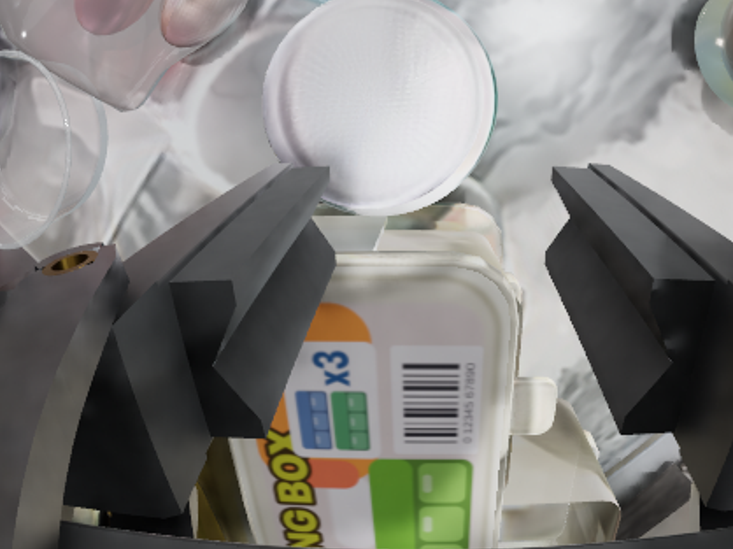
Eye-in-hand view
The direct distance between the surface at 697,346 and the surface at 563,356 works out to 18.9 centimeters.
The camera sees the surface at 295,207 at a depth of 8.1 centimeters.
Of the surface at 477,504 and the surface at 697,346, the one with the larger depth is the surface at 477,504.
